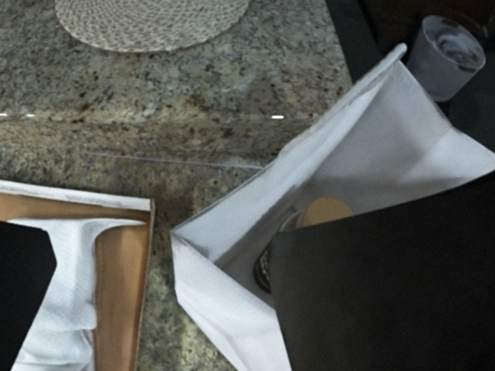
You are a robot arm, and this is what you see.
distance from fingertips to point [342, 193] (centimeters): 36
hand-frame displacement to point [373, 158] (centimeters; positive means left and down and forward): -18, 10, 22
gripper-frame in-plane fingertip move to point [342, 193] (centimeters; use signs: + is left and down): -18, 16
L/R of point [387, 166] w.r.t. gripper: right
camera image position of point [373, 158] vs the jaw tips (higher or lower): higher
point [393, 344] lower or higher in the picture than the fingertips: lower
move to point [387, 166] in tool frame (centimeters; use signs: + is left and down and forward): -19, 9, 21
